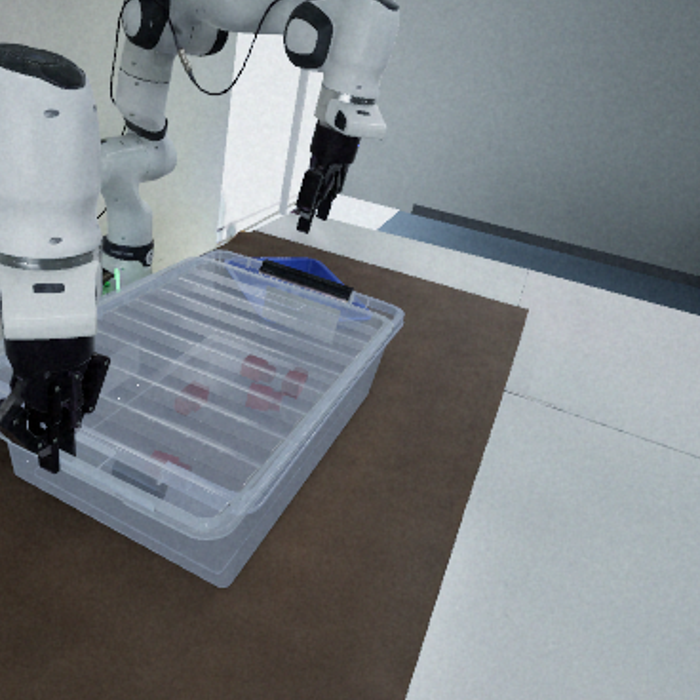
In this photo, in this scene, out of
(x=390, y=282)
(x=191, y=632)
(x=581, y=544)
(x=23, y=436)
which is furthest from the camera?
(x=390, y=282)

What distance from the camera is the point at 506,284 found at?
1.808m

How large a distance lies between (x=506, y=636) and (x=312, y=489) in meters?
0.303

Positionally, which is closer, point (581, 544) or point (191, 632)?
point (191, 632)

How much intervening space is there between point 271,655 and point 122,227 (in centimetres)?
107.5

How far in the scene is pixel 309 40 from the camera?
897 mm

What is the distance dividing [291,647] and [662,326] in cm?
145.0

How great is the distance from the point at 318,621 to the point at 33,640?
311 millimetres

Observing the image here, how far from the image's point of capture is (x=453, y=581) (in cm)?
79.5

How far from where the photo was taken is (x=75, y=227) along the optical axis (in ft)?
1.368

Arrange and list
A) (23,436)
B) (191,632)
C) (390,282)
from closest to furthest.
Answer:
1. (23,436)
2. (191,632)
3. (390,282)

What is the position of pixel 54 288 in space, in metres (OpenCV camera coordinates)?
(-0.214, -0.045, 0.407)

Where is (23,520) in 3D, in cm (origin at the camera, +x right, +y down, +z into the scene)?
(-41.1, 21.5, 69.4)

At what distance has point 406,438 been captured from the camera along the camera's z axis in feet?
3.420

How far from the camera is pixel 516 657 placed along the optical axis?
71.9cm

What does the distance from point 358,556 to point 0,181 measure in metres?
0.611

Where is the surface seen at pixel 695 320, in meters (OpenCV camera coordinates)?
(0.912, -0.075, 1.836)

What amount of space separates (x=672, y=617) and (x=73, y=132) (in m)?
0.886

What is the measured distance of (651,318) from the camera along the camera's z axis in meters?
1.784

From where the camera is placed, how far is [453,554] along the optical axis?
0.837m

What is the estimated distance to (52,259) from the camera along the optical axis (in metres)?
0.412

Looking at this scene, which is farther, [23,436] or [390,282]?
[390,282]
